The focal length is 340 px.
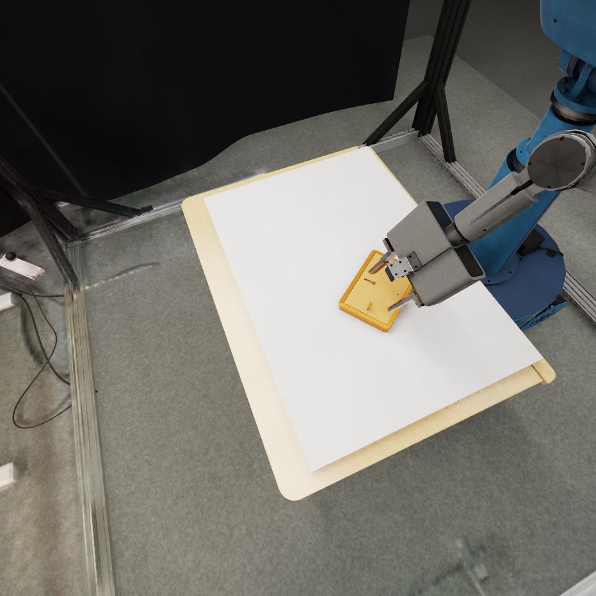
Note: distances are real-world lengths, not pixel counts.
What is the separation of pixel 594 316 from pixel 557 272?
0.39 metres

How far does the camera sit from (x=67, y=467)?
3.796 feet

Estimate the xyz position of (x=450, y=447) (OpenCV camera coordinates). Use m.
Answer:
(0.514, 0.505, 1.112)

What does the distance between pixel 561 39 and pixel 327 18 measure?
4.760ft

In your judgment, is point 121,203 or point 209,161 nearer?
point 121,203

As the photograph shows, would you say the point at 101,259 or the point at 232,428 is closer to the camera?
the point at 232,428

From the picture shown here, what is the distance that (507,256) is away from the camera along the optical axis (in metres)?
1.03

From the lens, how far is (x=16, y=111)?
141.0cm

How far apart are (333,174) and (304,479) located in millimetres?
765

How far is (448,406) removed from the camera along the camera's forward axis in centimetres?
63.6

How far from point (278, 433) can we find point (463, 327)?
1.424ft

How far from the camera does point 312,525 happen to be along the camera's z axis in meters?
1.03

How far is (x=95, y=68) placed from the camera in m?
1.35

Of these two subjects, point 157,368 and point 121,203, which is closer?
point 157,368

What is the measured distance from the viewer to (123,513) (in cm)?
107.7

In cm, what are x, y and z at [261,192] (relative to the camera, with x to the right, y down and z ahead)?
(-9.8, -28.9, 93.0)

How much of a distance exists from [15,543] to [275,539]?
0.80 m

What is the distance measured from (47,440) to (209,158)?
4.939 feet

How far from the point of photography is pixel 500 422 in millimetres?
1141

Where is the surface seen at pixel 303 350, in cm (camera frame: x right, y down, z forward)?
(1.3, 10.9, 69.1)

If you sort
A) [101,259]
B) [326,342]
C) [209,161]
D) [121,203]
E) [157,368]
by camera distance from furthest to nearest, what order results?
[209,161] → [121,203] → [101,259] → [157,368] → [326,342]

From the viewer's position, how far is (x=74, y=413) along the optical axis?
48.39 inches

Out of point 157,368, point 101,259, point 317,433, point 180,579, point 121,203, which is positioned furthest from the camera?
point 121,203
